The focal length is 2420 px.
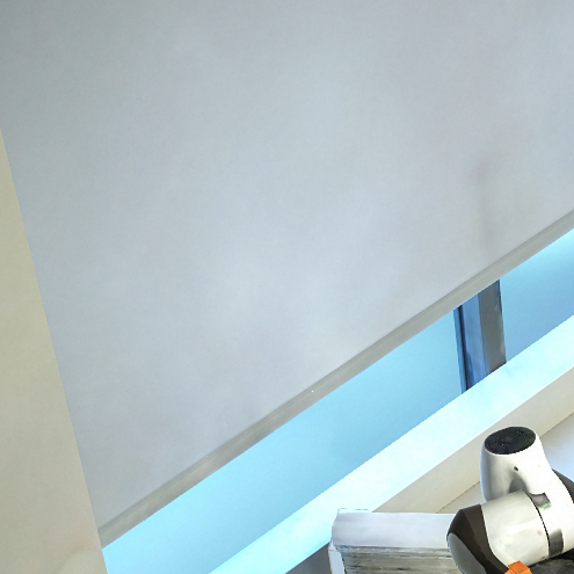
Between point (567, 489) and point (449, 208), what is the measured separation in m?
0.859

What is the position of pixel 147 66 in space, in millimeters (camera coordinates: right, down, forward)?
(-190, -301, 3318)

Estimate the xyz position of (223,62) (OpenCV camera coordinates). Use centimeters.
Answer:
(-9.0, -31.6, 341.1)

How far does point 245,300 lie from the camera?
364.5 centimetres

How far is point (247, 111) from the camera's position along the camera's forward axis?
3484 millimetres

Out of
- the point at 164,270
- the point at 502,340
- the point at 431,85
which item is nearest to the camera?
the point at 164,270

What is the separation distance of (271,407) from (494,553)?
2.606 ft

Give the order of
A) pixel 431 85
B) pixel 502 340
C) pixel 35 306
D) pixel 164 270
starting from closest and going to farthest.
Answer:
pixel 35 306
pixel 164 270
pixel 431 85
pixel 502 340

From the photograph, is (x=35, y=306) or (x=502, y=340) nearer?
(x=35, y=306)

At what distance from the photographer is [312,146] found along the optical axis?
142.00 inches

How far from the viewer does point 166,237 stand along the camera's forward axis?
3476mm

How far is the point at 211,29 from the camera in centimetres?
337.1

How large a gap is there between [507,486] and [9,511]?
2.376ft

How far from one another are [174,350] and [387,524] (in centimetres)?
47.6

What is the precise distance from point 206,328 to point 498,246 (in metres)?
0.627

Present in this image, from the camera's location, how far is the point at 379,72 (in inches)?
143.31

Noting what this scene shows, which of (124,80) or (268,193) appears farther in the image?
(268,193)

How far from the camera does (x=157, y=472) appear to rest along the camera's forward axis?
12.032 ft

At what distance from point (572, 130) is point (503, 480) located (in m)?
1.015

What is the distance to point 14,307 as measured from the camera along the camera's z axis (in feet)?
10.693

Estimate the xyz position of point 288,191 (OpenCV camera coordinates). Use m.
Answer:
(0.002, -0.142, 3.611)

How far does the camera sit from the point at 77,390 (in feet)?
11.417

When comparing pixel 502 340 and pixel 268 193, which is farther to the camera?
pixel 502 340
